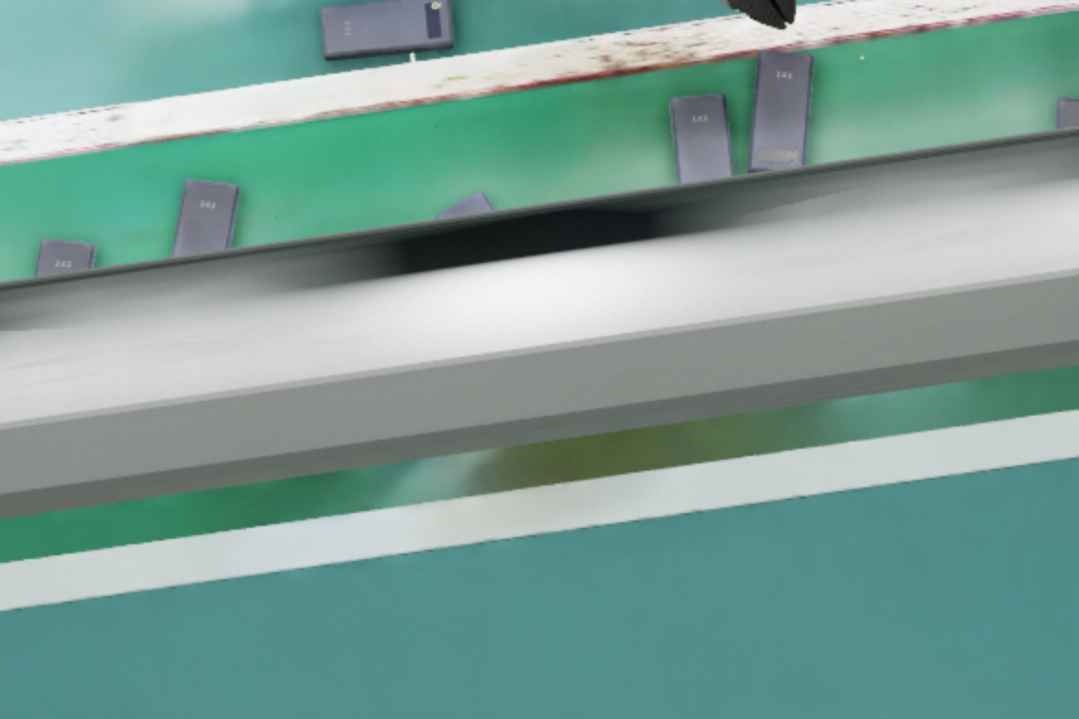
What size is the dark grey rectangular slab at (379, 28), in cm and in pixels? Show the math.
Real size ≈ 11.3 cm
Opposite edges: (322, 34), (452, 21)
Size in the image = √((452 − 322)² + (34 − 21)²) = 131 px
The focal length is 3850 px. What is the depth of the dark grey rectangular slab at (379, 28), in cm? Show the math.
Distance = focal length × real size ÷ size in the image = 3850 × 11.3 ÷ 131 = 332.1 cm
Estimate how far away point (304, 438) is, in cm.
218.9
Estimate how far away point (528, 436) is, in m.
2.195
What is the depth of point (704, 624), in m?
3.114
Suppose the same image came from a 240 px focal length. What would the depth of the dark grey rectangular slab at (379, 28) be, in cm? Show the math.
Distance = focal length × real size ÷ size in the image = 240 × 11.3 ÷ 131 = 20.7 cm
